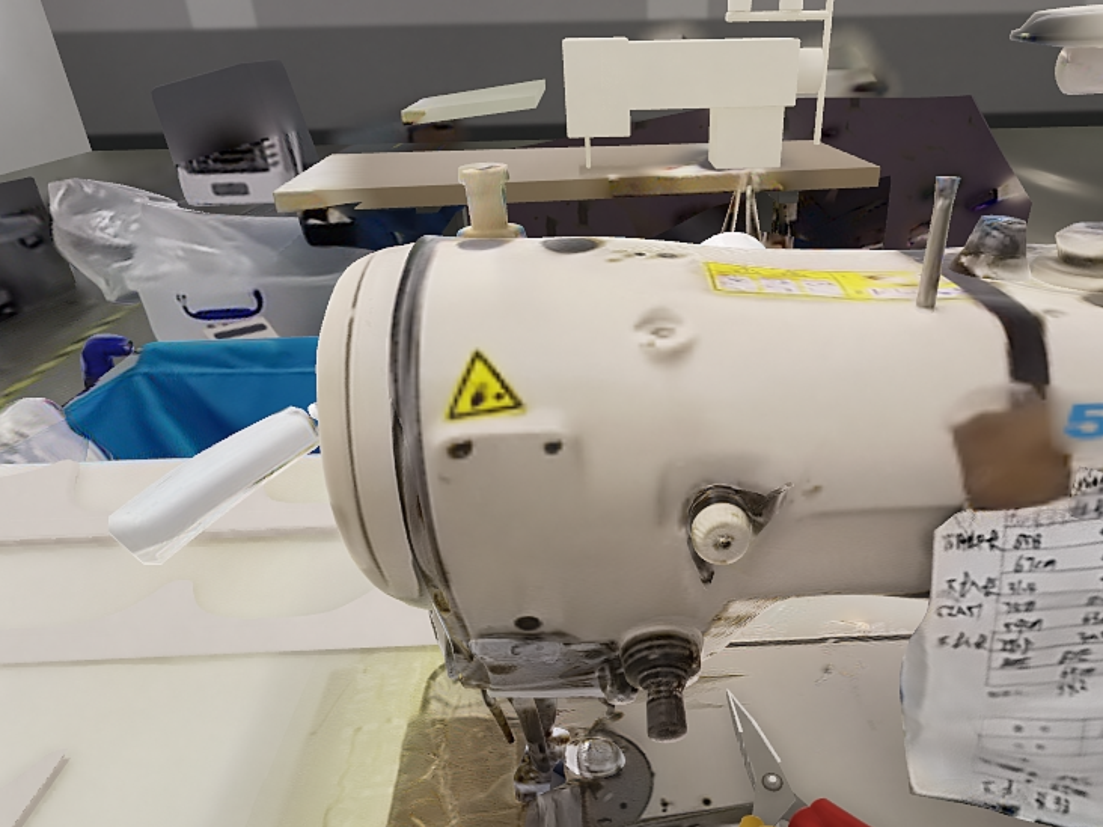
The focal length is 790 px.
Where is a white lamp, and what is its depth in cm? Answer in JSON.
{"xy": [196, 500], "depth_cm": 30.1}
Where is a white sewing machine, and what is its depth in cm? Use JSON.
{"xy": [834, 415], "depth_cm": 21.5}
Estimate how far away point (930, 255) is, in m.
0.219
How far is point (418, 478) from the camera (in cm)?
21.8
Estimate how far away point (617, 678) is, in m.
0.278
